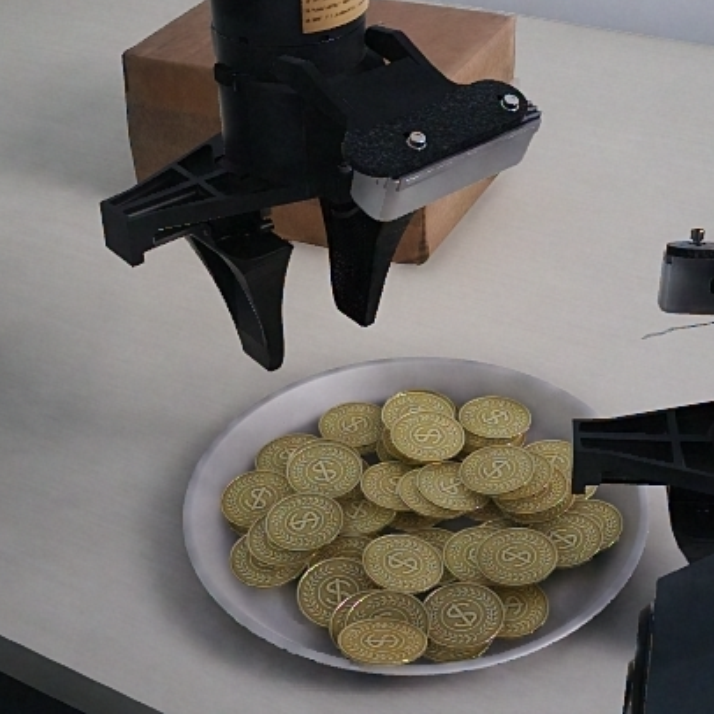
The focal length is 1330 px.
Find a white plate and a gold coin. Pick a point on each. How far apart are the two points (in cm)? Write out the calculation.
White plate: at (271, 618), depth ≈ 53.9 cm
Gold coin: at (396, 646), depth ≈ 50.5 cm
Offset in the image plane ≈ 5.0 cm
Depth offset = 53.9 - 50.5 = 3.4 cm
Distance = sqrt(offset in the image plane^2 + depth offset^2) = sqrt(5.0^2 + 3.4^2) = 6.0 cm
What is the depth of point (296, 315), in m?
0.728
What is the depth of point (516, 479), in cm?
58.7
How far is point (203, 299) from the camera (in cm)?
74.5
